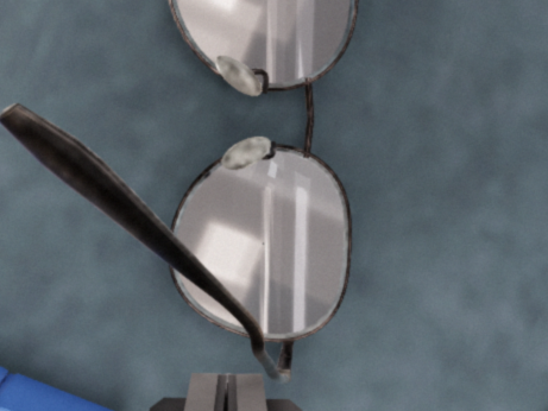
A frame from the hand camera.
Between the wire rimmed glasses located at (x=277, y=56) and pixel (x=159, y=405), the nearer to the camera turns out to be pixel (x=159, y=405).
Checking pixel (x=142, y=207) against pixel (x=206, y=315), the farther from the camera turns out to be pixel (x=206, y=315).
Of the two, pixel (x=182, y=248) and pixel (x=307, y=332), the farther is pixel (x=307, y=332).
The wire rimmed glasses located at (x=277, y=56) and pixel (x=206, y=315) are 7.2 cm apart.
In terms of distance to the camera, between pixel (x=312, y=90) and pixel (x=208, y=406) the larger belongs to pixel (x=312, y=90).
